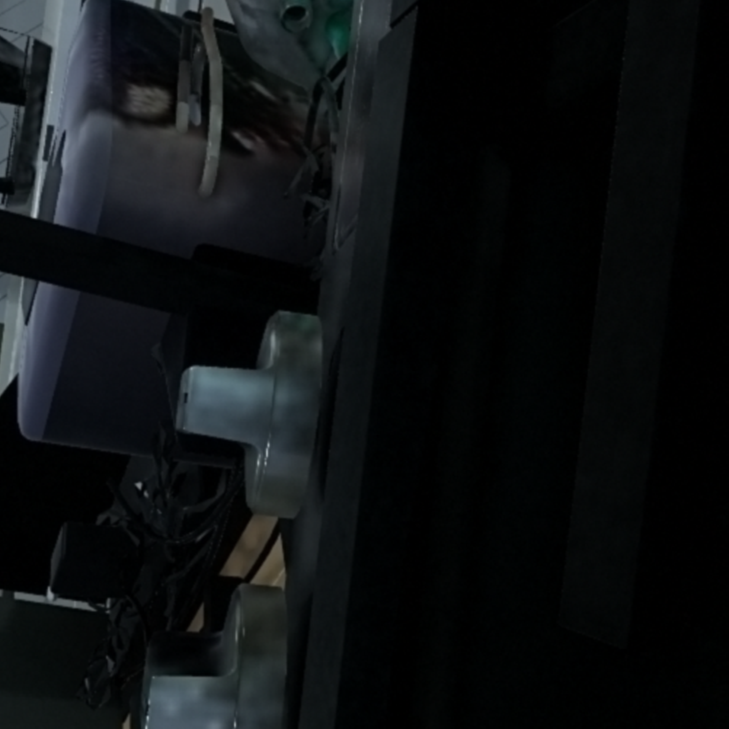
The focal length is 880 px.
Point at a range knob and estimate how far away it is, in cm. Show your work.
Position in the image: (293, 383)
Edge pixels: (177, 401), (317, 418)
Size in the image = √((317 - 177)² + (418 - 401)²) = 141 px
Actual size ≈ 3.3 cm
Distance = focal length × actual size / size in the image = 880 × 3.3 / 141 = 20.6 cm
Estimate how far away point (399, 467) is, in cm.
13.7
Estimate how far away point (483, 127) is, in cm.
14.3
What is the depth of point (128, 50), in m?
0.64
